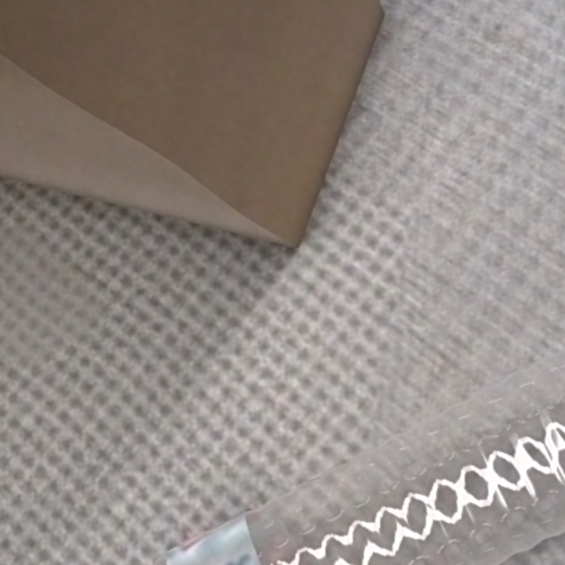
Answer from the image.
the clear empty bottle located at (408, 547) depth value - 14.9 in
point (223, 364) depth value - 19.0 in
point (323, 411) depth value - 18.1 in
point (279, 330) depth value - 18.8 in
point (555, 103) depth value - 18.5 in
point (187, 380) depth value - 19.1 in
